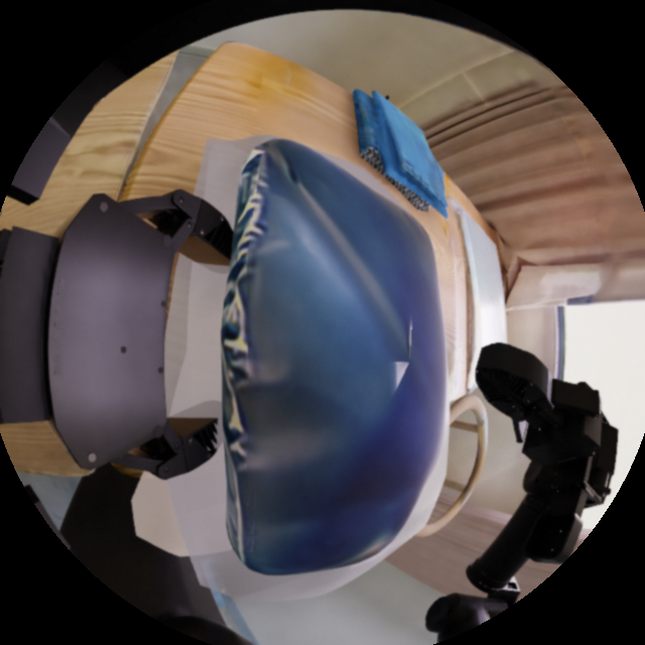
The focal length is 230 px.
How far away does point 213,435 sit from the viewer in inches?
4.69

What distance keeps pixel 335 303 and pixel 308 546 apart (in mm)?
150

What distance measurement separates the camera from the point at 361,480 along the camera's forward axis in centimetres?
12.1

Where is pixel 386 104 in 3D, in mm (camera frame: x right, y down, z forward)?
(118, -403, 289)

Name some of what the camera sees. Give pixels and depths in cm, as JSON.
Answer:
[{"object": "white flat package", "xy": [488, 306], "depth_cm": 50.5}, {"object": "blue jeans", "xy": [405, 151], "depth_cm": 27.5}, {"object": "wooden chair", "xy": [481, 425], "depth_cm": 64.8}]

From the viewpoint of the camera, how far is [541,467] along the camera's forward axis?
170 millimetres

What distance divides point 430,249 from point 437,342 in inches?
4.31

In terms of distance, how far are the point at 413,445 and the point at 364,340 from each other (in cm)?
10.2

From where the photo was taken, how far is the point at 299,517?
3.80 inches

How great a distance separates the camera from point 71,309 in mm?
36

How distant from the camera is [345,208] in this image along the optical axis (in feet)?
0.51

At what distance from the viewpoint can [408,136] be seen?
303mm

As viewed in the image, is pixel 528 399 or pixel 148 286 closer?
pixel 148 286

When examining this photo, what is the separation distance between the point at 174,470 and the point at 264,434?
52 mm

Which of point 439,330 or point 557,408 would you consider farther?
point 439,330

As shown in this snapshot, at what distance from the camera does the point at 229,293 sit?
4.89 inches

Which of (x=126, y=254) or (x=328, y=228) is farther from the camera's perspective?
(x=328, y=228)

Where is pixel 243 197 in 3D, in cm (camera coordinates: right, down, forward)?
(-5.2, -8.2, 13.2)
